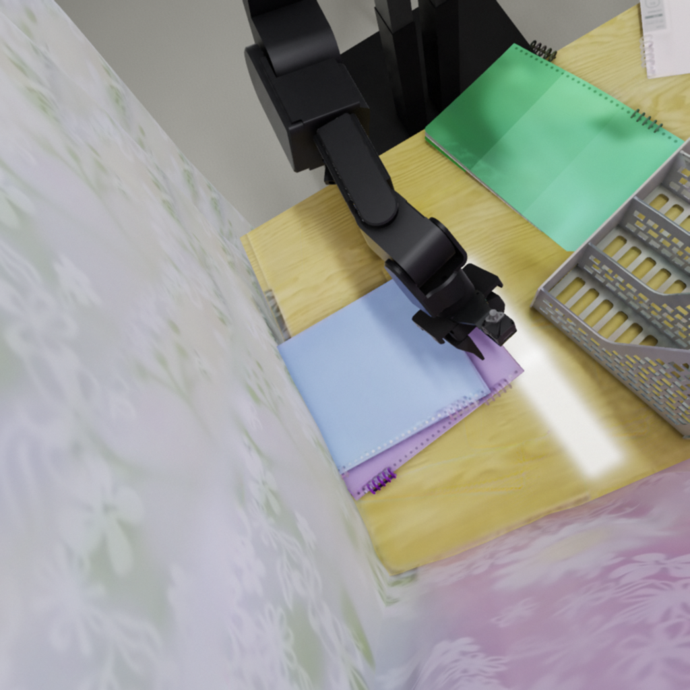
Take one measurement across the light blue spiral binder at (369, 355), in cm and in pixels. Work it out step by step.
Actual size ≈ 21.1 cm
Edge pixels: (342, 308), (415, 433)
Apparent size = √((415 - 342)² + (433 - 308)²) = 145 px
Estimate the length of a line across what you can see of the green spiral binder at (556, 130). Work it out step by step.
Actual size ≈ 21.2 cm
Edge pixels: (502, 201), (593, 85)
Apparent size = √((593 - 502)² + (201 - 85)²) = 147 px
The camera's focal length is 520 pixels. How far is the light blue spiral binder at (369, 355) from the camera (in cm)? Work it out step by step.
Depth = focal length × actual size / apparent size = 520 × 21.1 / 145 = 75.7 cm
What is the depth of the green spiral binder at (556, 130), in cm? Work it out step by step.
Depth = focal length × actual size / apparent size = 520 × 21.2 / 147 = 75.0 cm
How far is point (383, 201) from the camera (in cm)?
55.9
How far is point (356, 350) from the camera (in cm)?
75.7
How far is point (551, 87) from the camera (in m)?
0.766
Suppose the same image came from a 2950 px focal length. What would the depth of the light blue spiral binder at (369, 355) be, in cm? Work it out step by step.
Depth = focal length × actual size / apparent size = 2950 × 21.1 / 145 = 429.3 cm
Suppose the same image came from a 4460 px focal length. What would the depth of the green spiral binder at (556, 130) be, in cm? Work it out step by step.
Depth = focal length × actual size / apparent size = 4460 × 21.2 / 147 = 643.2 cm
